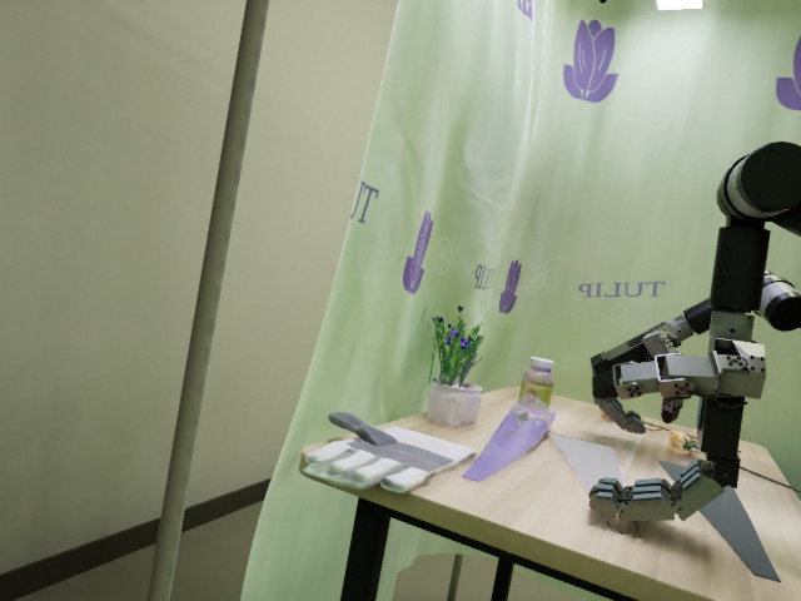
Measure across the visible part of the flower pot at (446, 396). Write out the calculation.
Real size ≈ 18.6 cm
Edge pixels: (453, 425), (460, 316)
Apparent size = √((460 - 453)² + (425 - 316)²) = 109 px
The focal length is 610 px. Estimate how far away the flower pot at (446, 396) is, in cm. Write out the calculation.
Distance from the camera = focal length · real size / apparent size = 610 · 18.6 / 109 = 104.1 cm
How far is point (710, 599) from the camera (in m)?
0.544
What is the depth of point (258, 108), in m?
2.038
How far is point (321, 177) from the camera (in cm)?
242.7
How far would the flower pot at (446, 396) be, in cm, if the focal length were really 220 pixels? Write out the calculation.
Distance from the camera = focal length · real size / apparent size = 220 · 18.6 / 109 = 37.5 cm
